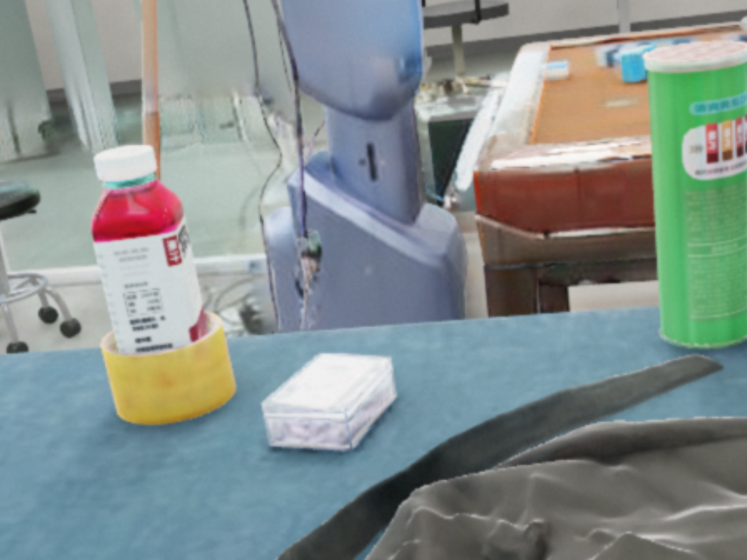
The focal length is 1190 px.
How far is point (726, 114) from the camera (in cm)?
78.0
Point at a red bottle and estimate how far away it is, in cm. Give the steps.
Location: (159, 300)
Endpoints: (100, 273), (191, 254)
Size in pixels = √((191 − 100)² + (273 − 254)²) = 93 px
Actual size ≈ 6.6 cm
Distance = focal length × actual size / size in pixels = 1190 × 6.6 / 93 = 84.5 cm
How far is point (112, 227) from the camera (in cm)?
79.8
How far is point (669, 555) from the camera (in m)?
0.53
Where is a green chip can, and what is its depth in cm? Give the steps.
Location: (692, 214)
Endpoints: (697, 71), (704, 348)
Size in pixels = √((704 − 697)² + (348 − 71)²) = 277 px
Actual size ≈ 19.3 cm
Distance = focal length × actual size / size in pixels = 1190 × 19.3 / 277 = 82.9 cm
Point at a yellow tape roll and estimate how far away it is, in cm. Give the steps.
Location: (145, 394)
Endpoints: (110, 383), (229, 357)
Size in pixels = √((229 − 110)² + (383 − 357)²) = 122 px
Actual size ≈ 8.6 cm
Distance = focal length × actual size / size in pixels = 1190 × 8.6 / 122 = 83.9 cm
